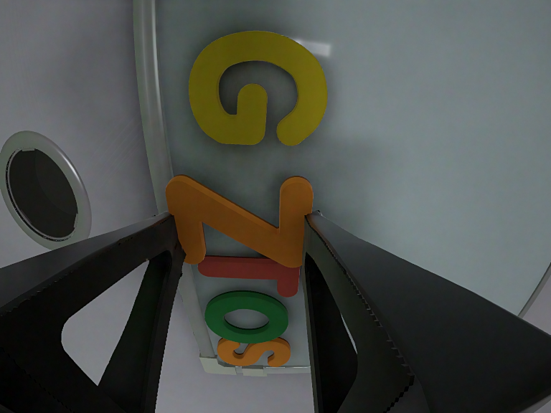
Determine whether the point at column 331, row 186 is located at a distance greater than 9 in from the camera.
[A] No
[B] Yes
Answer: [A] No
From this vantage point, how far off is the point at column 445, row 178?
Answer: 4 in
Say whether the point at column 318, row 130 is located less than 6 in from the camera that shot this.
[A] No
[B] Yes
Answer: [B] Yes
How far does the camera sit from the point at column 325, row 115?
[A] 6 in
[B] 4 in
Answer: [B] 4 in
